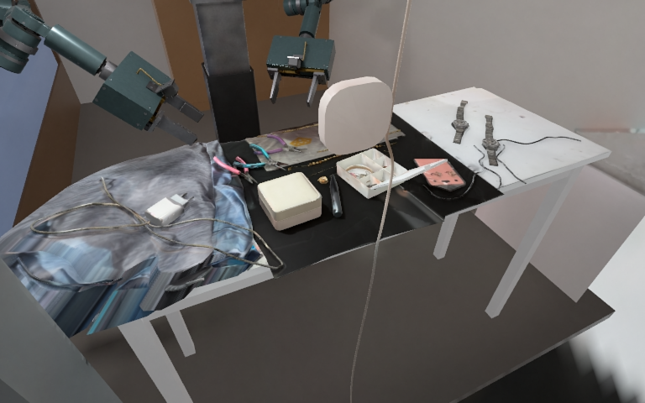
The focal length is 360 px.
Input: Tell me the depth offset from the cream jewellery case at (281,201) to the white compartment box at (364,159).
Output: ~16.0 centimetres
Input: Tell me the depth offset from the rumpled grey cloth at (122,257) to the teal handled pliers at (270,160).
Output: ~28.5 centimetres
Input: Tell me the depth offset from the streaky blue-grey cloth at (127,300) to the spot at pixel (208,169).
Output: ~23.4 centimetres
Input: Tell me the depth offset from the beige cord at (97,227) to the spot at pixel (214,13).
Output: ~42.2 centimetres
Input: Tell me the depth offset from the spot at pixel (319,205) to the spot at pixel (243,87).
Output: ~42.3 centimetres
